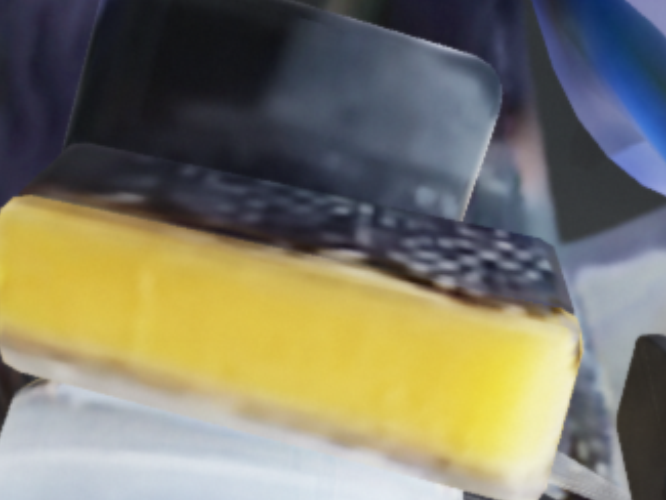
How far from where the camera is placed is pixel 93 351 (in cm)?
12.3

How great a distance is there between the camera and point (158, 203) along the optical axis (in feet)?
0.423

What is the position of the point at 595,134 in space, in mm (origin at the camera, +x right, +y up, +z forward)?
(41, 18, 162)

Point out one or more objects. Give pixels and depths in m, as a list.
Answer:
- sponge [191, 281]: 0.120 m
- dark translucent case [388, 95]: 0.143 m

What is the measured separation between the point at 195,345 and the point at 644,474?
0.054m

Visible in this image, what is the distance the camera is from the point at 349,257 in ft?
0.414

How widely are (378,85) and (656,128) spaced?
0.050 m

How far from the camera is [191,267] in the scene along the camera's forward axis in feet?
0.393

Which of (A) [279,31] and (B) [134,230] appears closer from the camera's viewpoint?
(B) [134,230]

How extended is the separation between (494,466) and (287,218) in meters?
0.041

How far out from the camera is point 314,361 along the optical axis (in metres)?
0.123

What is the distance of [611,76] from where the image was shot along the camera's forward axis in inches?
4.53

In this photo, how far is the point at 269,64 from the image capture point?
0.469ft

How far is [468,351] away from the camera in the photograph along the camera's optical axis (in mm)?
122

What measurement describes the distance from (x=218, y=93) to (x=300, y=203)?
0.067ft

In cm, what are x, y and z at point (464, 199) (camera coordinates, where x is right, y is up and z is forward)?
(1.9, 0.7, 14.8)
